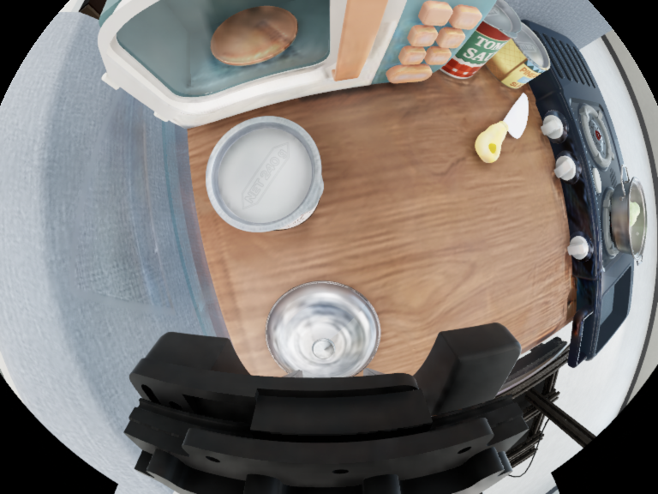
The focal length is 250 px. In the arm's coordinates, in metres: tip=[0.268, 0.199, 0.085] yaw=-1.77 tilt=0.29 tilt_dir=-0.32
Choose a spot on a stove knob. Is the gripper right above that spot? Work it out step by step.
Stove knob: pixel (567, 166)
Going straight down, the gripper lands at: (331, 353)
Error right in the image ~ 0.258 m
Error up in the image ~ 0.161 m
Image right, in the arm's axes = (cos(yaw), sin(yaw)) = (cos(-1.77), sin(-1.77)) = (-0.198, -0.980)
Image up, in the arm's axes = (-sin(yaw), cos(yaw)) = (0.980, -0.198)
Move = error right * image right + error up * image up = 0.258 * (-0.198, -0.980) + 0.161 * (0.980, -0.198) = (0.107, -0.285) m
Goal = tip + move = (0.268, 0.199) + (0.107, -0.285) = (0.375, -0.086) m
Distance to move = sqrt(0.107**2 + (-0.285)**2) = 0.304 m
Lined up (within 0.02 m)? 0.304 >= 0.02, so no
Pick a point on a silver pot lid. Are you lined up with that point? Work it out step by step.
Silver pot lid: pixel (348, 344)
Going straight down, the gripper lands at: (331, 353)
Error right in the image ~ 0.014 m
Error up in the image ~ 0.007 m
Image right, in the arm's axes = (cos(yaw), sin(yaw)) = (cos(-1.77), sin(-1.77)) = (-0.198, -0.980)
Image up, in the arm's axes = (-sin(yaw), cos(yaw)) = (0.980, -0.198)
Move = error right * image right + error up * image up = 0.014 * (-0.198, -0.980) + 0.007 * (0.980, -0.198) = (0.004, -0.015) m
Goal = tip + move = (0.268, 0.199) + (0.004, -0.015) = (0.272, 0.184) m
Distance to move = sqrt(0.004**2 + (-0.015)**2) = 0.016 m
Lined up (within 0.02 m)? 0.016 < 0.02, so yes
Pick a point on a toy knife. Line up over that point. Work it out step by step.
Toy knife: pixel (487, 153)
Going straight down, the gripper lands at: (331, 353)
Error right in the image ~ 0.138 m
Error up in the image ~ 0.159 m
Image right, in the arm's axes = (cos(yaw), sin(yaw)) = (cos(-1.77), sin(-1.77)) = (-0.198, -0.980)
Image up, in the arm's axes = (-sin(yaw), cos(yaw)) = (0.980, -0.198)
Move = error right * image right + error up * image up = 0.138 * (-0.198, -0.980) + 0.159 * (0.980, -0.198) = (0.128, -0.167) m
Goal = tip + move = (0.268, 0.199) + (0.128, -0.167) = (0.396, 0.032) m
Distance to move = sqrt(0.128**2 + (-0.167)**2) = 0.210 m
Lined up before the move (within 0.02 m)? 0.210 >= 0.02, so no
